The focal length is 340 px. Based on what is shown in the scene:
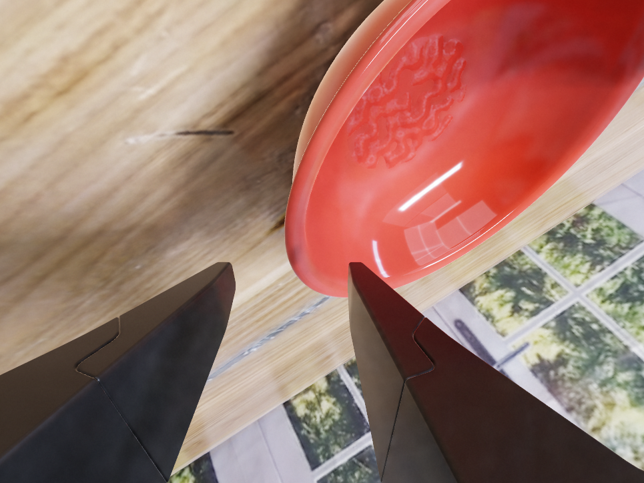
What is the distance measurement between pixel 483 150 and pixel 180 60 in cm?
16.1

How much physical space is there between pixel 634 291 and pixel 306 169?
541 mm

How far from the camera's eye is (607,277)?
1.471ft

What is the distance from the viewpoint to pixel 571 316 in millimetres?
446

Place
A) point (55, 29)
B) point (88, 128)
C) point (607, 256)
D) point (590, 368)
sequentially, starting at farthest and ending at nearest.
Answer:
point (607, 256) > point (590, 368) > point (88, 128) > point (55, 29)

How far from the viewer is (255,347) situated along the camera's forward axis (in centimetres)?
31.4

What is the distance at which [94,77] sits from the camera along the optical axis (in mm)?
100

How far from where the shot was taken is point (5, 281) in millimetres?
139

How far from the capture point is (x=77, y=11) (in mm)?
88

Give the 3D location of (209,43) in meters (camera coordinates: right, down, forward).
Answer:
(-0.036, -0.063, 0.107)

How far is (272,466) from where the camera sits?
523mm

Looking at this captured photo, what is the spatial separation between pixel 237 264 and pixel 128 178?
0.09 metres

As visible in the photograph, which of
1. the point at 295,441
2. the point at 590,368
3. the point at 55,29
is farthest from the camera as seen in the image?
the point at 295,441

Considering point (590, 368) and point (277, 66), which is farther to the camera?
point (590, 368)

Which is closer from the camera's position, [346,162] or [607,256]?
[346,162]

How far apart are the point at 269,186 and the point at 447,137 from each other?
10.2 cm

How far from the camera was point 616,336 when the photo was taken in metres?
0.42

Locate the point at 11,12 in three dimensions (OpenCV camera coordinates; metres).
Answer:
(-0.076, -0.056, 0.083)

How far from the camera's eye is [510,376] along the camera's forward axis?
44.4 cm

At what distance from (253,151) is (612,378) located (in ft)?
1.67

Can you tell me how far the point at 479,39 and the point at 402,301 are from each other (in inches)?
5.19

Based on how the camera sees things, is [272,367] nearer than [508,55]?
No

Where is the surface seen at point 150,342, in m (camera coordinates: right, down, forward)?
(-0.031, 0.018, 0.061)
